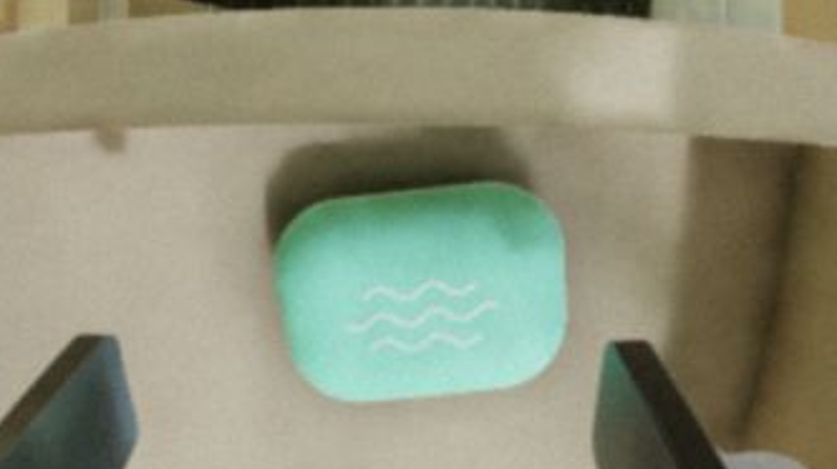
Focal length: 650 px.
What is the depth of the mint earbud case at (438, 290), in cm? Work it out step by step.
Real span ≈ 5.8 cm
Edge pixels: (279, 307), (564, 277)
Apparent span = sqrt((564 - 279)^2 + (307 - 277)^2) = 287 px
Depth = focal length * real span / apparent span = 650 * 5.8 / 287 = 13.1 cm
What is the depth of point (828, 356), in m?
0.122
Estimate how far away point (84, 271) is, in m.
0.148
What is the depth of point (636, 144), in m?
0.137
